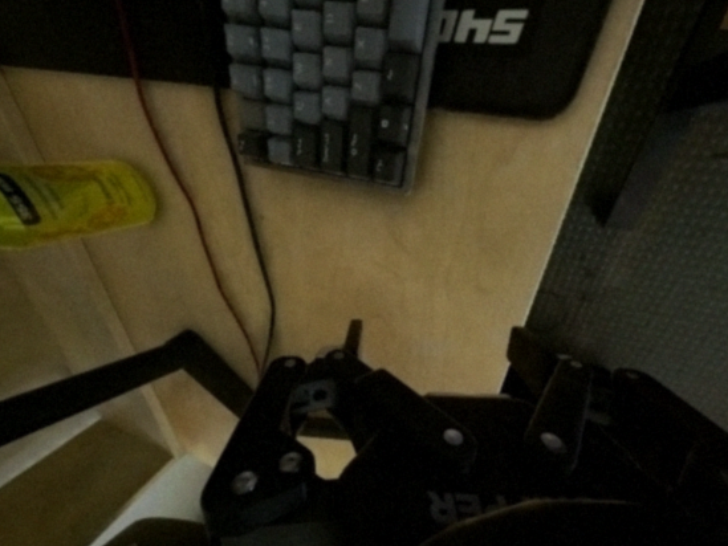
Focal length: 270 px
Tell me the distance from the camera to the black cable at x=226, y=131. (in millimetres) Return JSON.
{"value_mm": 253}

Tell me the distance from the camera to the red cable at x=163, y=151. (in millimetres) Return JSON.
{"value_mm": 287}

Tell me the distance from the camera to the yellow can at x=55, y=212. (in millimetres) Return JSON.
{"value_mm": 255}

